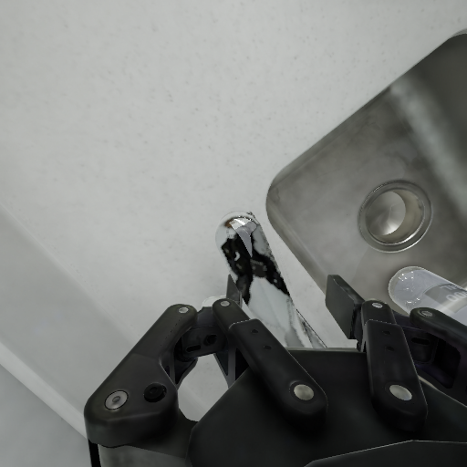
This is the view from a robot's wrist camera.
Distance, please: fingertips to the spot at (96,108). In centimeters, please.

23.2 cm

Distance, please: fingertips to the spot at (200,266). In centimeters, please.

13.0 cm

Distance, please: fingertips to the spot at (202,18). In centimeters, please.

23.6 cm

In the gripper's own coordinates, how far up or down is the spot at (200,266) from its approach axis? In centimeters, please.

down 2.9 cm

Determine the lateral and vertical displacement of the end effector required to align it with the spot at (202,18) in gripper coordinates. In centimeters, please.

left 5.9 cm; up 20.0 cm

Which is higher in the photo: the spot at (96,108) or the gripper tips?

the spot at (96,108)

